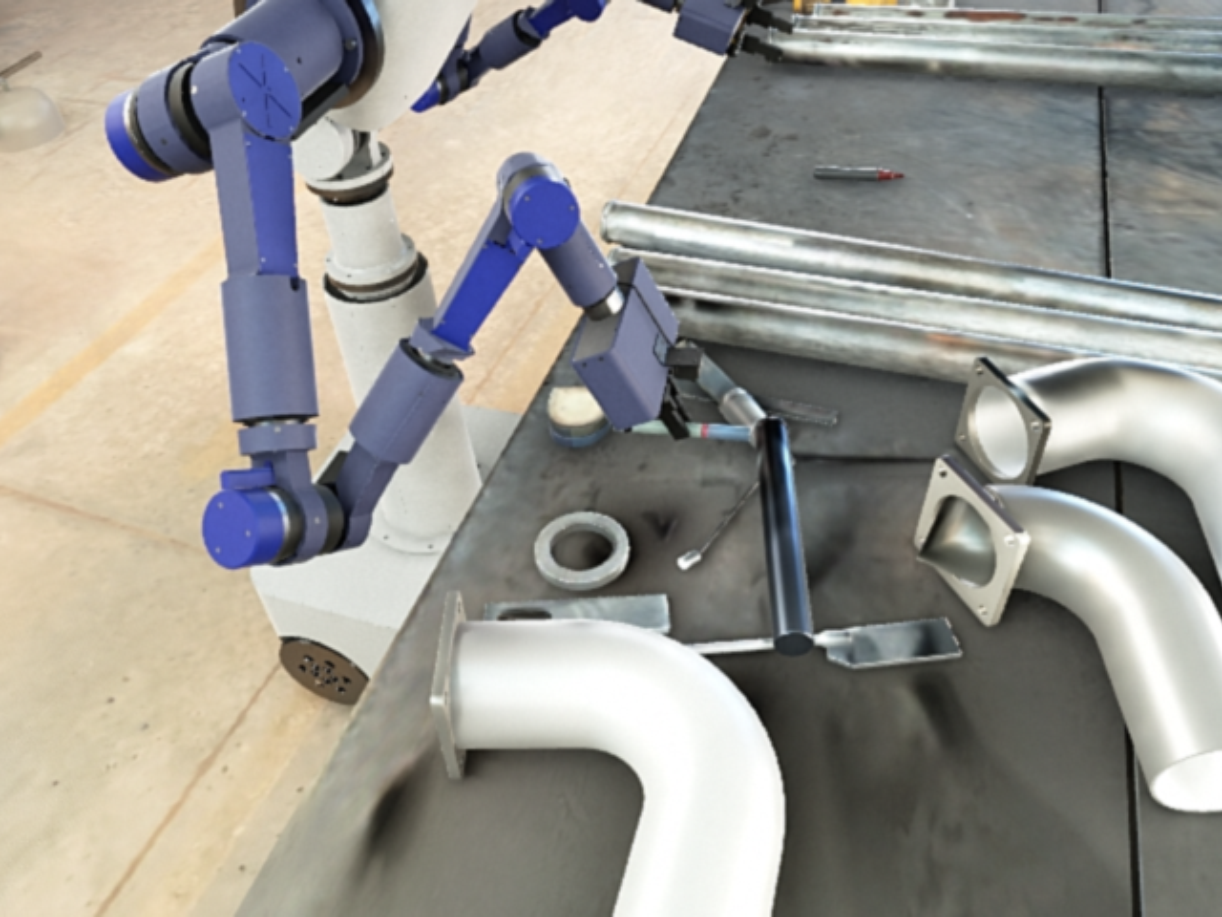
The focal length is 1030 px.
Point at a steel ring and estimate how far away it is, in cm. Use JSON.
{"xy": [608, 526], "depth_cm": 97.1}
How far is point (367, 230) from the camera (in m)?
1.433
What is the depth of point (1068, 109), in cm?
152.3
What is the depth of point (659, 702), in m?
0.730
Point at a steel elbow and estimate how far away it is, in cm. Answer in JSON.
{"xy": [1009, 436], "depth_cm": 100.9}
